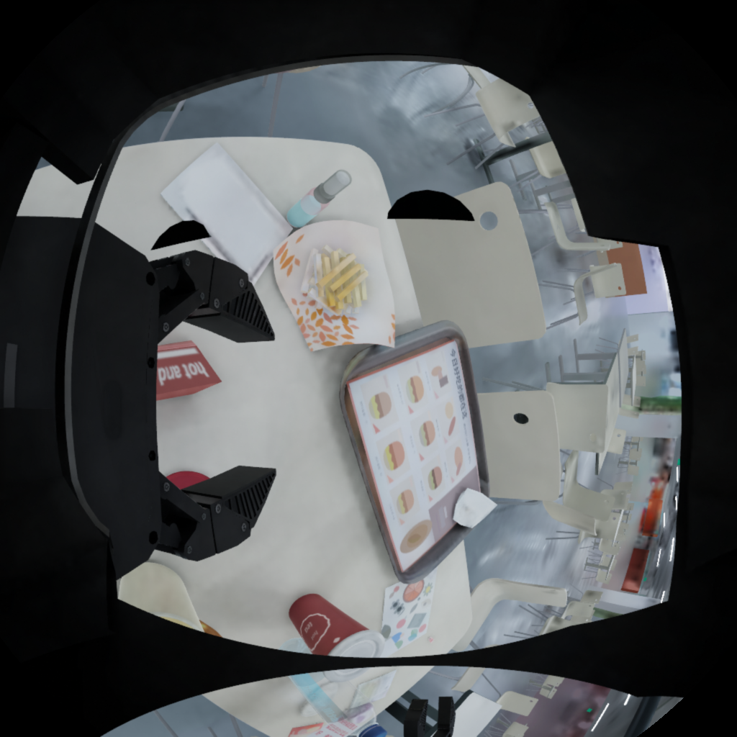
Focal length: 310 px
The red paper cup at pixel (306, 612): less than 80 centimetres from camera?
Yes.
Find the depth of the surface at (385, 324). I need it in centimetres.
40.0 centimetres.
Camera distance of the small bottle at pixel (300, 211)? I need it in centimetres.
33.6 centimetres.
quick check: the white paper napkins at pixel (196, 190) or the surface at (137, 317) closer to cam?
The surface at (137, 317).
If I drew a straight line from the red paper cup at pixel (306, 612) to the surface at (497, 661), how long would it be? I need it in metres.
0.453 metres.
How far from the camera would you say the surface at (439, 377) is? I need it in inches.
21.0 inches.
